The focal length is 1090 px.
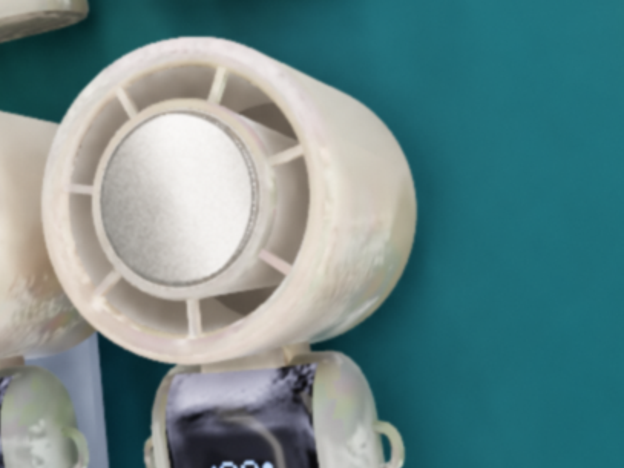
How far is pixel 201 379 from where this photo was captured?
197mm

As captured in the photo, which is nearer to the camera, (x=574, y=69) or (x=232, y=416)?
(x=232, y=416)

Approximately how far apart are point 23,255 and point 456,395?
0.296ft

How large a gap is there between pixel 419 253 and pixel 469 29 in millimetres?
47

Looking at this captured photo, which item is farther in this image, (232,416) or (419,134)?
(419,134)

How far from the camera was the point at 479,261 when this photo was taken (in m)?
0.22

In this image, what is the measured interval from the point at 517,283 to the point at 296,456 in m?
0.06

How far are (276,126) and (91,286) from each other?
57 mm

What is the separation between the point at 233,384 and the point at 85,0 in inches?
3.93

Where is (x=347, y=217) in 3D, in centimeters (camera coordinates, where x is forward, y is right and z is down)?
(17.6, 0.6, -0.3)

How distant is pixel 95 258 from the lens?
7.59 inches

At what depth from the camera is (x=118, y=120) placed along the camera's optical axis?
194 millimetres

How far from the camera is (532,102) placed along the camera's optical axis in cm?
22.0

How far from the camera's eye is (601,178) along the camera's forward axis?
21.5 centimetres

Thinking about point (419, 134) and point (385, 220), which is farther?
point (419, 134)

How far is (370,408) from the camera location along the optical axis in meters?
0.20

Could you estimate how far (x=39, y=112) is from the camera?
0.26 m

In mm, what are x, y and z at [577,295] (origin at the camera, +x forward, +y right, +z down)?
(216, 51, 12)

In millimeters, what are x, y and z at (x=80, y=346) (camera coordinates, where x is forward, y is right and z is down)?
(247, -53, 26)

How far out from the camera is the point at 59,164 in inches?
7.36
